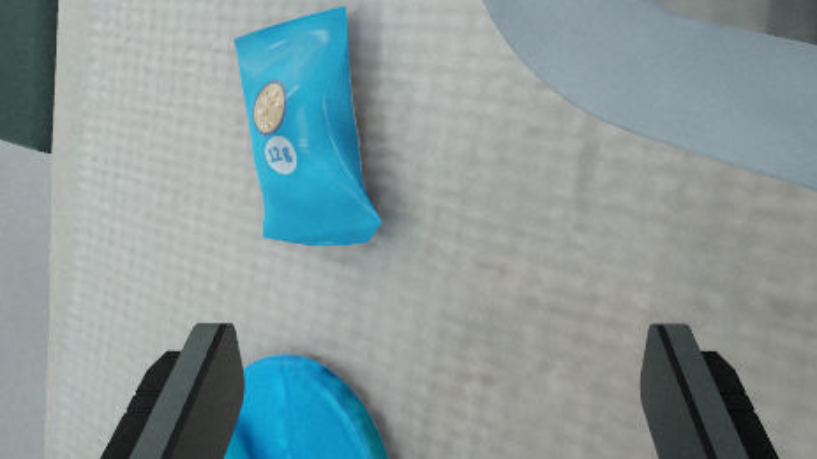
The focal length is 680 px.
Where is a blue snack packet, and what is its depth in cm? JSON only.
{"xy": [304, 184], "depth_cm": 28.6}
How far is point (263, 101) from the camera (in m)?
0.291
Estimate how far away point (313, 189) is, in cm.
28.5
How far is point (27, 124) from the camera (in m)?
0.973
